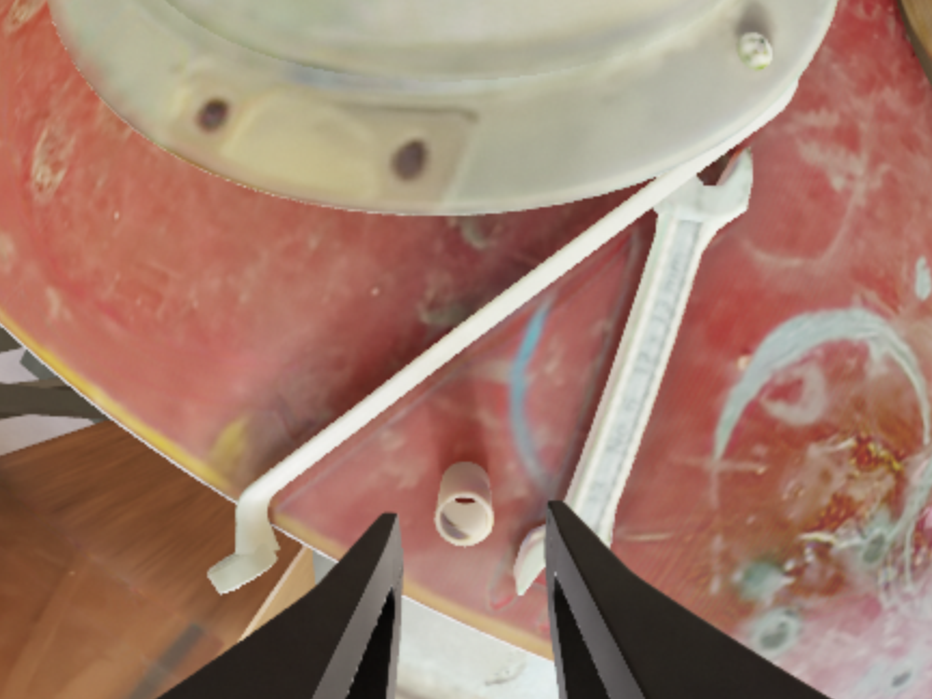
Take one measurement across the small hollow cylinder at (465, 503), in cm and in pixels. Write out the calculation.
Real span ≈ 1.2 cm
Edges: (437, 503), (491, 503)
Apparent span = 491 - 437 = 54 px
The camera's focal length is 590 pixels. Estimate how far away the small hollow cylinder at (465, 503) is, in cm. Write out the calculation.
Distance = focal length · real span / apparent span = 590 · 1.2 / 54 = 13.1 cm
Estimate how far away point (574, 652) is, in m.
0.091
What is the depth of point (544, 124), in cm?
10.2
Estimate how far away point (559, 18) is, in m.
0.093
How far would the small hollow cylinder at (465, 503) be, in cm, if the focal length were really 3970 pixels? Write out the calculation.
Distance = focal length · real span / apparent span = 3970 · 1.2 / 54 = 88.2 cm
